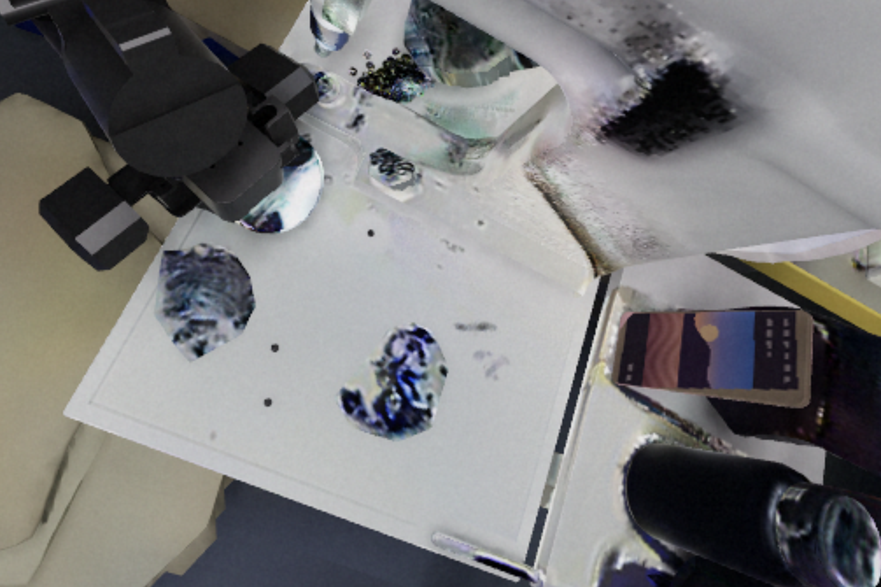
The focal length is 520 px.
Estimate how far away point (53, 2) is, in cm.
21.1
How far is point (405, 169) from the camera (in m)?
0.46
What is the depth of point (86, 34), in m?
0.22
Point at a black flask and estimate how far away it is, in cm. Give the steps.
Pixel: (741, 514)
Edge pixels: (710, 560), (728, 454)
Span in the image = √((728 − 710)² + (560 − 454)²) = 108 px
Real span ≈ 8.0 cm
Distance from the camera = focal length × real span ÷ span in the image = 520 × 8.0 ÷ 108 = 38.5 cm
